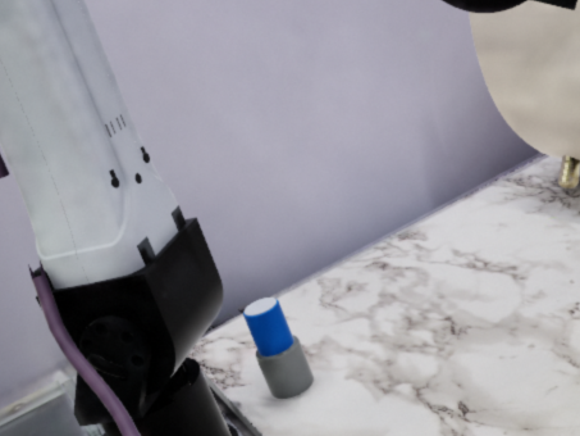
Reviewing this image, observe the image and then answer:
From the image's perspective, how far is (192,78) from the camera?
2.598 ft

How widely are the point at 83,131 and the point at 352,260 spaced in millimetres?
410

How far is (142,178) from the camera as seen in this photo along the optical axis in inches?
17.60

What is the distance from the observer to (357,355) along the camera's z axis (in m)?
0.63

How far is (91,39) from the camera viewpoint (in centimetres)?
43.0

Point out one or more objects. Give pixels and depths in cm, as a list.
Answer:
- grey blue cylinder (281,377): 59.8 cm

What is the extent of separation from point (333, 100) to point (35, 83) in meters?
0.46

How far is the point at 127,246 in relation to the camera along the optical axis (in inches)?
16.89

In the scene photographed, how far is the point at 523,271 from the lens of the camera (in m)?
0.66

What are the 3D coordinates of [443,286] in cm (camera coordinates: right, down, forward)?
(11.9, 5.3, 68.0)

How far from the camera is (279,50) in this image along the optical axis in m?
0.82

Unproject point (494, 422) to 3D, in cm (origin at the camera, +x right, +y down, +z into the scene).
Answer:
(11.7, 11.7, 49.8)

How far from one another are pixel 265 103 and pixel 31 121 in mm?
417

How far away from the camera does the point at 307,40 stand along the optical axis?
828 mm
